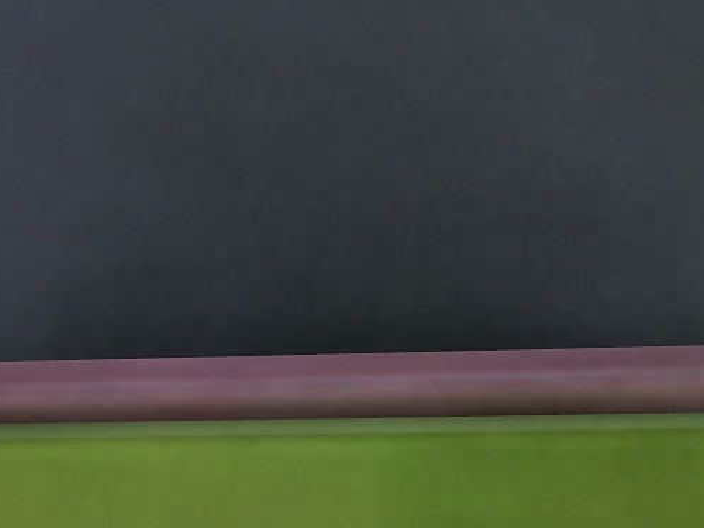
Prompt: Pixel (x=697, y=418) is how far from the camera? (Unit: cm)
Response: 6.3 centimetres

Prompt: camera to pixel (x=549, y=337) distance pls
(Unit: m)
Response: 0.125 metres

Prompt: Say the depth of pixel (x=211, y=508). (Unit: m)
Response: 0.057 metres

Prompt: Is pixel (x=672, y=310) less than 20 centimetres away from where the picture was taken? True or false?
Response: true

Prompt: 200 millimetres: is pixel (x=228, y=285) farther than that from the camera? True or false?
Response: false

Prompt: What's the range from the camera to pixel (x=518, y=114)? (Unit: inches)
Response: 4.9 inches

